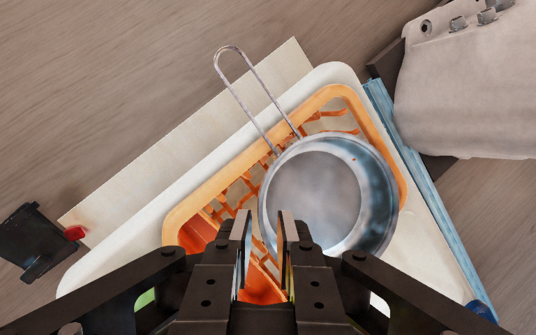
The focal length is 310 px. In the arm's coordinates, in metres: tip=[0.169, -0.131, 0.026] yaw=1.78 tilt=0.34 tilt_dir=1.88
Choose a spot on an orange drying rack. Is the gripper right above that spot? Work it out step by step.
Orange drying rack: at (203, 225)
Going straight down, the gripper lands at: (227, 189)
Offset right in the picture ≈ -0.020 m
Offset up in the picture ≈ -0.022 m
Picture right, in the arm's axes = (cos(yaw), sin(yaw)) = (cos(1.78), sin(1.78)) = (-0.208, 0.978)
Picture up, in the arm's axes = (-sin(yaw), cos(yaw)) = (-0.978, -0.208)
Move = offset right * picture right + offset up * picture up = -0.020 * (-0.208, 0.978) + (-0.022) * (-0.978, -0.208) = (0.026, -0.015) m
Target = tip + move = (0.169, -0.131) + (0.026, -0.015) = (0.195, -0.146) m
Distance to move = sqrt(0.026^2 + (-0.015)^2) = 0.030 m
Lined up (within 0.02 m)? 0.030 >= 0.02, so no
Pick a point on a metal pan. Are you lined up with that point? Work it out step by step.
Metal pan: at (351, 201)
Going straight down, the gripper lands at: (227, 189)
Offset right in the picture ≈ 0.089 m
Offset up in the picture ≈ -0.007 m
Picture right, in the arm's axes = (cos(yaw), sin(yaw)) = (cos(1.78), sin(1.78)) = (-0.208, 0.978)
Picture up, in the arm's axes = (-sin(yaw), cos(yaw)) = (-0.978, -0.208)
Move = offset right * picture right + offset up * picture up = 0.089 * (-0.208, 0.978) + (-0.007) * (-0.978, -0.208) = (-0.012, 0.088) m
Target = tip + move = (0.169, -0.131) + (-0.012, 0.088) = (0.157, -0.043) m
Distance to move = sqrt((-0.012)^2 + 0.088^2) = 0.089 m
Lined up (within 0.02 m)? 0.089 >= 0.02, so no
